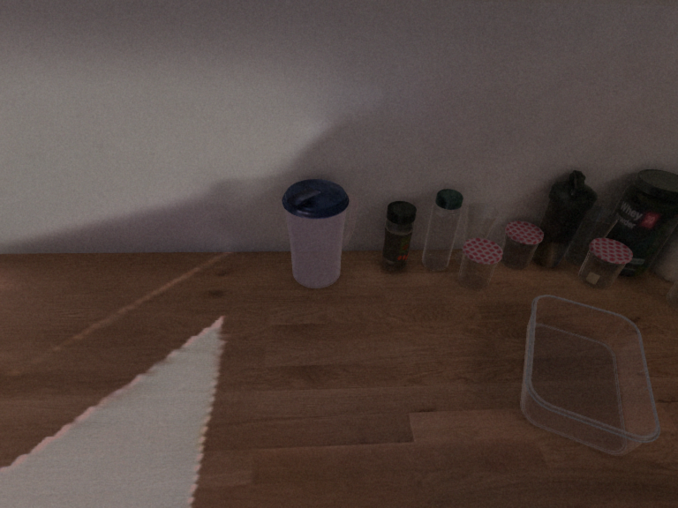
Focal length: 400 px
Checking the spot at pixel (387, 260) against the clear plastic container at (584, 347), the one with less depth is the clear plastic container at (584, 347).
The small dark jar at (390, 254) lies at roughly nine hundred thirty-two millimetres from the camera.
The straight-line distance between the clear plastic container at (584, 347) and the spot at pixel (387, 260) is four hundred forty-one millimetres.
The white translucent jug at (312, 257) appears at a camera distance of eight hundred forty-six millimetres.
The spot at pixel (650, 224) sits eight hundred seventy-seven millimetres from the camera.
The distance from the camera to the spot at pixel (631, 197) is eight hundred ninety-one millimetres.
